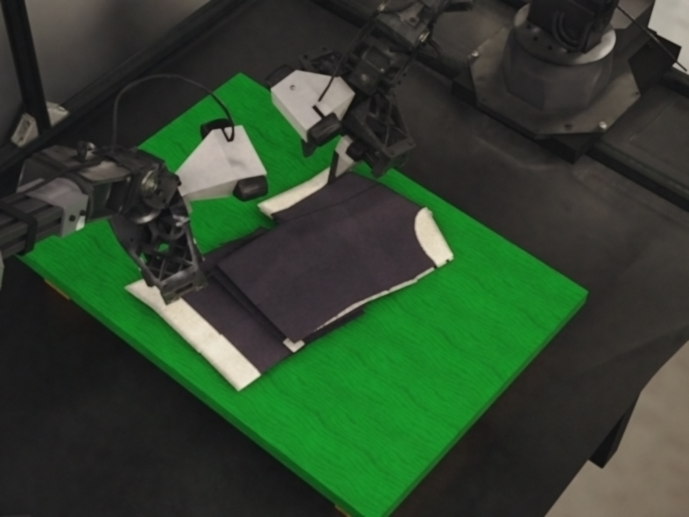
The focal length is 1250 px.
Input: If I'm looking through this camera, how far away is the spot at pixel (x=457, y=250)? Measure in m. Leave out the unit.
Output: 1.35
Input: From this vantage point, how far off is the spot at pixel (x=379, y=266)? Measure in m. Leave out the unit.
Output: 1.31
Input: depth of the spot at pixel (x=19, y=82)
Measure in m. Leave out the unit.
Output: 1.45
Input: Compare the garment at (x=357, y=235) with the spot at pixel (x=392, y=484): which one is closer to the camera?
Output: spot at pixel (x=392, y=484)
